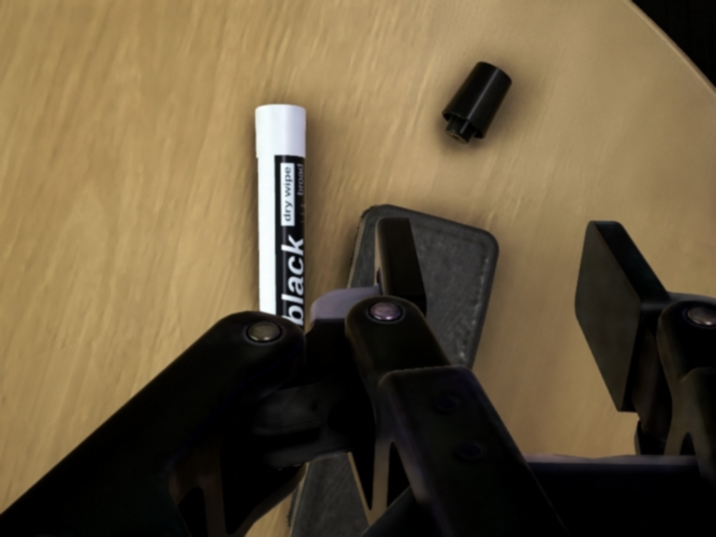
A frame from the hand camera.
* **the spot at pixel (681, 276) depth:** 0.309 meters.
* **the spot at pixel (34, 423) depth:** 0.304 meters.
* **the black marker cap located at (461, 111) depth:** 0.292 meters.
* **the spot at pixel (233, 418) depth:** 0.107 meters.
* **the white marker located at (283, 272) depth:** 0.290 meters.
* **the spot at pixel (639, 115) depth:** 0.311 meters.
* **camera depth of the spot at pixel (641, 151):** 0.310 meters.
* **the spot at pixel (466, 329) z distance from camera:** 0.278 meters.
